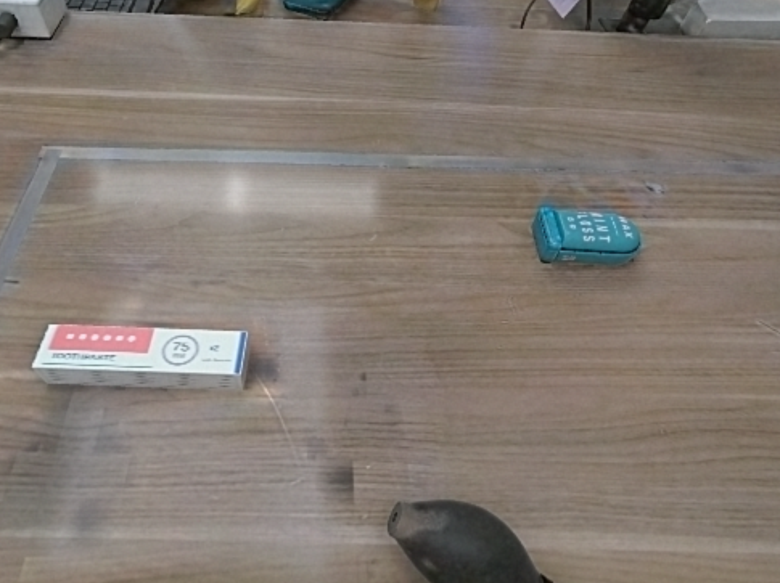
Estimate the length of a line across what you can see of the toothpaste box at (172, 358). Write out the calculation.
True size ≈ 14.9 cm
Edge pixels: (36, 353), (247, 361)
Apparent size = sqrt((247 - 36)^2 + (361 - 353)^2) = 211 px
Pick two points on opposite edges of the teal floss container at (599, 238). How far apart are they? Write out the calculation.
True size ≈ 7.2 cm
Edge pixels: (559, 236), (641, 241)
Apparent size = sqrt((641 - 559)^2 + (241 - 236)^2) = 82 px
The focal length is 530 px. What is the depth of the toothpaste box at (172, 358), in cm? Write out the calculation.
Distance from the camera = focal length * true size / apparent size = 530 * 14.9 / 211 = 37.4 cm
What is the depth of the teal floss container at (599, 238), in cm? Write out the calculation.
Distance from the camera = focal length * true size / apparent size = 530 * 7.2 / 82 = 46.5 cm
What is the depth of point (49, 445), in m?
0.365
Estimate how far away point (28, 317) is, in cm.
42.3
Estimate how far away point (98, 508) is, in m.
0.343
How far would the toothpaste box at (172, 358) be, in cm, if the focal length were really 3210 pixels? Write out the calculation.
Distance from the camera = focal length * true size / apparent size = 3210 * 14.9 / 211 = 226.7 cm
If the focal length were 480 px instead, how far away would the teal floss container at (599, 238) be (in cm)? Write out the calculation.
Distance from the camera = focal length * true size / apparent size = 480 * 7.2 / 82 = 42.1 cm
